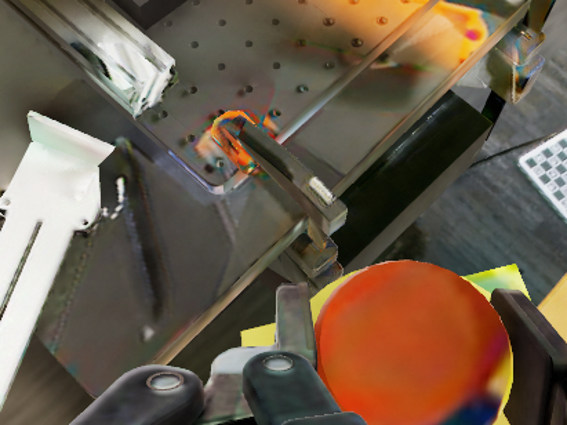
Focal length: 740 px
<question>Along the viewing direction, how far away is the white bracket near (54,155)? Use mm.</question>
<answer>464</answer>
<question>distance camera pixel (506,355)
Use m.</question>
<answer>0.148</answer>
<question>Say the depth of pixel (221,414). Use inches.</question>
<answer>4.7</answer>
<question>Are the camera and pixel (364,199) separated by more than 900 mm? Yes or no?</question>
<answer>no</answer>
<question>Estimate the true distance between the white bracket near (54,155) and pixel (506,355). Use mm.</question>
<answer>373</answer>
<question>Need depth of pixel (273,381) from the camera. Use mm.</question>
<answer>116</answer>
